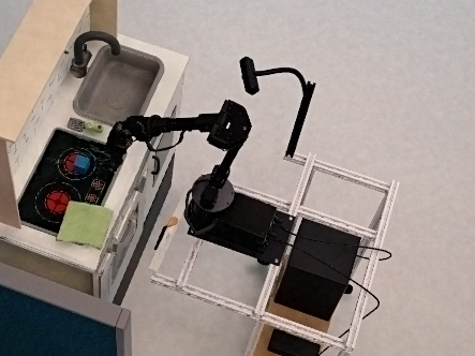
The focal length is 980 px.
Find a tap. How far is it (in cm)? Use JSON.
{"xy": [82, 70], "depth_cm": 248.3}
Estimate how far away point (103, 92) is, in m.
2.573
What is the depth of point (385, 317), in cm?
294.8
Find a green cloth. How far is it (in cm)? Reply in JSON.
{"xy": [76, 226], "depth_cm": 227.9}
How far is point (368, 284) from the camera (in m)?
2.287
